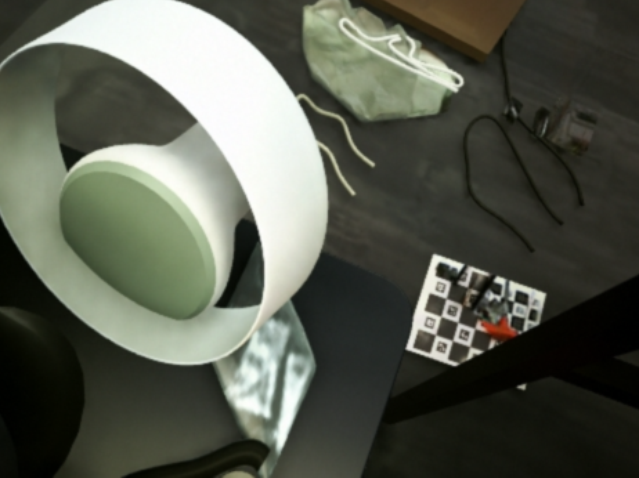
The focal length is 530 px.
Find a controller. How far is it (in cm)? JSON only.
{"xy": [125, 207], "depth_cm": 13.6}
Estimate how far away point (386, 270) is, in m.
1.16
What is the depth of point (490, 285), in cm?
116.0
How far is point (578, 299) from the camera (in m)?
1.19
